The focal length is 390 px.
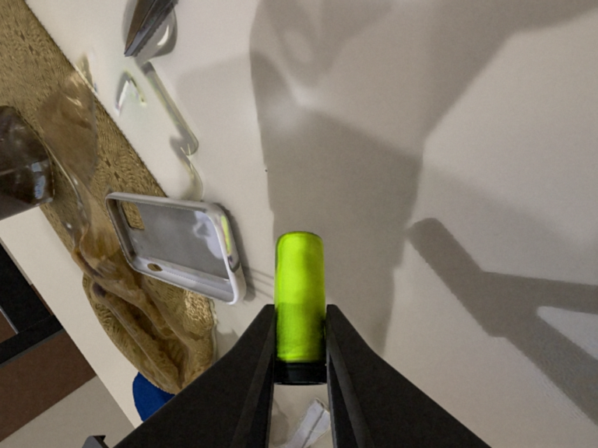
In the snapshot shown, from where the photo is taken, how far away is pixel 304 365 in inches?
4.49

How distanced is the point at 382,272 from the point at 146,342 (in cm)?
28.1

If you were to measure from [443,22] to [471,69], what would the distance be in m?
0.018

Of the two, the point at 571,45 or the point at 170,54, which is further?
the point at 170,54

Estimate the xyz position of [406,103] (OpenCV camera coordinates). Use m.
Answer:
(0.040, -0.045, 0.146)

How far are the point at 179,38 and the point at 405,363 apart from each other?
0.684ft

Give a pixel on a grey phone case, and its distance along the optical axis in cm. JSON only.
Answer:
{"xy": [209, 245], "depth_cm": 26.9}

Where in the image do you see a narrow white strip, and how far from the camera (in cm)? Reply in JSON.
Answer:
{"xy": [318, 413], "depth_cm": 27.2}

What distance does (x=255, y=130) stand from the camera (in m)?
0.201

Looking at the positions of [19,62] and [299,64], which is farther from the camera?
[19,62]

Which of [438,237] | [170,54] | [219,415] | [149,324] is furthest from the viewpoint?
[149,324]

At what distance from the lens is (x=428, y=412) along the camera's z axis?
0.066 metres

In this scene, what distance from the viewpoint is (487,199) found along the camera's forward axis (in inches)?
5.60

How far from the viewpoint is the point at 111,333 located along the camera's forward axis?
426mm

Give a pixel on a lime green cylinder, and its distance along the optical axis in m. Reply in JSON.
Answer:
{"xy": [296, 274], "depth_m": 0.126}

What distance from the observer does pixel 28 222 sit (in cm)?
55.3

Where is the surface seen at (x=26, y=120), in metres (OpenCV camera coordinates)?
(-0.272, -0.104, 0.392)

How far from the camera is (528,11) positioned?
113 mm

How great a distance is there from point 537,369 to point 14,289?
3.375ft

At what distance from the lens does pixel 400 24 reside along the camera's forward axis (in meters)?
0.136
